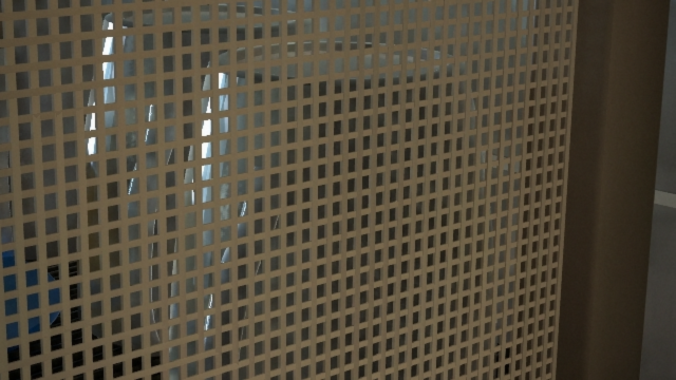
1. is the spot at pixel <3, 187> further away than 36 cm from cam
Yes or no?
yes
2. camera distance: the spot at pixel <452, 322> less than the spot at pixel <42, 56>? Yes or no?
yes
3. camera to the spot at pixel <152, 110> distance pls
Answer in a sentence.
Seen from the camera, the spot at pixel <152, 110> lies at a depth of 37.9 cm.
